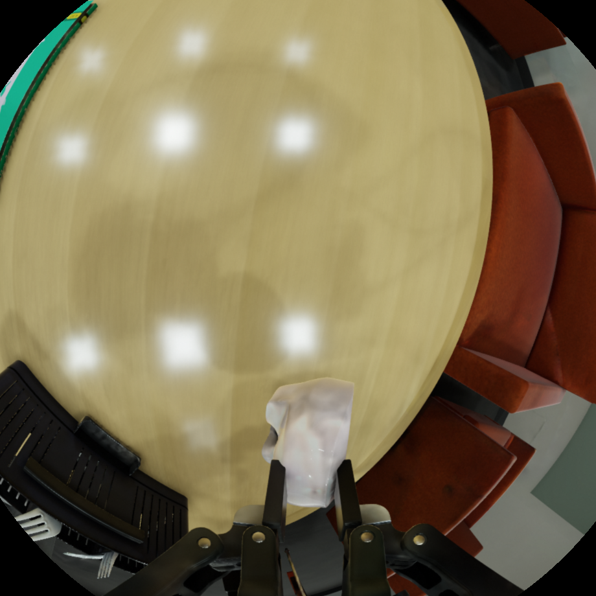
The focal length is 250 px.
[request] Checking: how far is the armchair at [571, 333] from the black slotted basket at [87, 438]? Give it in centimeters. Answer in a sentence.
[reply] Going straight from the armchair at [571, 333] to the black slotted basket at [87, 438] covers 123.9cm.
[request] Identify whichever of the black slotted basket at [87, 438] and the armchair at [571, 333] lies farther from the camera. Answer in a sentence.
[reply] Of the two, the black slotted basket at [87, 438] and the armchair at [571, 333], the farther is the armchair.
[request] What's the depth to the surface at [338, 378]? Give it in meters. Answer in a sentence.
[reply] The range from the camera to the surface at [338, 378] is 0.240m.
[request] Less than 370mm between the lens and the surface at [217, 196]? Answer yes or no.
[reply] yes
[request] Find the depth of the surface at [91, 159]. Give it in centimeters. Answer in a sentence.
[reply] The surface at [91, 159] has a depth from the camera of 13.0cm.
